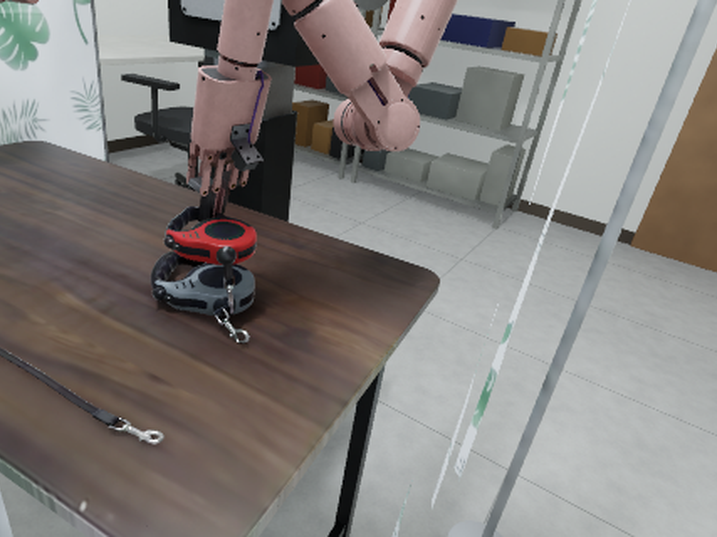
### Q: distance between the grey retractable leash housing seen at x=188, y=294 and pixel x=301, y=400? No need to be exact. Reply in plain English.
Approximately 0.21 metres.

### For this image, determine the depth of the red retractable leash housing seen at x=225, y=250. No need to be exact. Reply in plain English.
It's about 0.59 metres away.

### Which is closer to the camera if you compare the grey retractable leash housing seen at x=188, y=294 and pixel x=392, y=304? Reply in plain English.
The grey retractable leash housing seen at x=188, y=294 is closest.

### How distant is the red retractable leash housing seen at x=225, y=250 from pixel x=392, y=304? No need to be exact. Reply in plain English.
About 0.26 metres, straight-line.

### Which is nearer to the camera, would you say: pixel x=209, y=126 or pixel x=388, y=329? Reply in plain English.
Pixel x=209, y=126 is closest.

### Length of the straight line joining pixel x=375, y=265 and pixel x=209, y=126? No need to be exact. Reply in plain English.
It comes to 0.37 metres.

